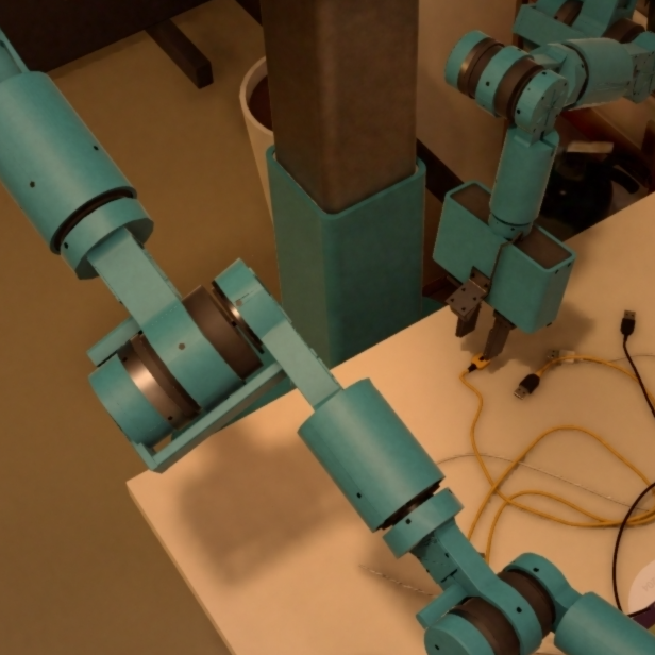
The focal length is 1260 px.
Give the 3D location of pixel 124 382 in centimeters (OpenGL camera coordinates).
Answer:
(-14.9, -4.0, -92.4)

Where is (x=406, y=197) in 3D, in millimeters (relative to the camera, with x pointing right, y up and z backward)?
(91, 149, -1444)

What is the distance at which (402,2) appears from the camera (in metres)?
1.240

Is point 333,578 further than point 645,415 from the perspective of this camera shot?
No

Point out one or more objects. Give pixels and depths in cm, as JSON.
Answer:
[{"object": "black usb cable", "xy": [627, 323], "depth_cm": 139.8}]

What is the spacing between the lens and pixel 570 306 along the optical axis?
4.672ft

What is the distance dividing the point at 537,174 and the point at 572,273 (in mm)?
317

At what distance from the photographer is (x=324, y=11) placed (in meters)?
1.189

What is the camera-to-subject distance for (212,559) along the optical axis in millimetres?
1242

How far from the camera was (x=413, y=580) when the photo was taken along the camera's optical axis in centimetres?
122.1

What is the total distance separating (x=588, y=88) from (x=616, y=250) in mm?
306

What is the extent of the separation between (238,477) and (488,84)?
0.473m

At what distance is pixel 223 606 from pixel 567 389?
0.436 m

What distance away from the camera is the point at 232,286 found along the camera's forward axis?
93.0 centimetres

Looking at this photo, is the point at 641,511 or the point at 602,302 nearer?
the point at 641,511

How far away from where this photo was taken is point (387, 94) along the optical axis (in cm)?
131.8

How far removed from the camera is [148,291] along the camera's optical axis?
0.944 metres

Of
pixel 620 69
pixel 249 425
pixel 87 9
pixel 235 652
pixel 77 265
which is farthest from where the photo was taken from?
pixel 87 9
